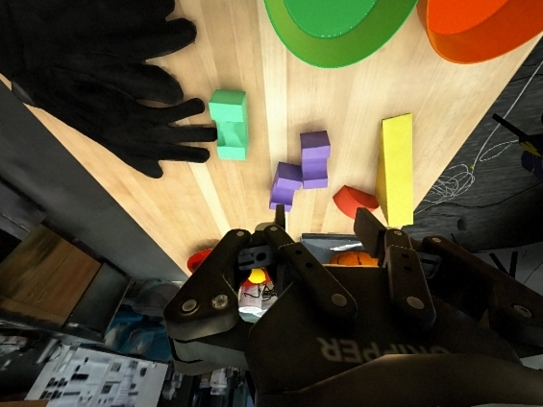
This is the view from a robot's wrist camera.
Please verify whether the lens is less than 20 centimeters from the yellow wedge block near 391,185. No.
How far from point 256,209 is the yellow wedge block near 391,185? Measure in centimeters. roughly 24.6 centimeters
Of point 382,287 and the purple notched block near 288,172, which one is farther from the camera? The purple notched block near 288,172 is the more distant one.
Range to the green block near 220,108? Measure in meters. 0.225 meters from the camera.
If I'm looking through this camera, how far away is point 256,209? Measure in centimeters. 41.8 centimeters or so.
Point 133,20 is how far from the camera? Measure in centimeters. Looks like 19.1 centimeters.
